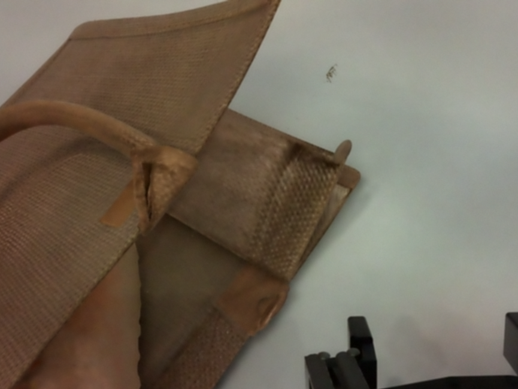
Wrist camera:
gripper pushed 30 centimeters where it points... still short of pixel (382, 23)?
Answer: no
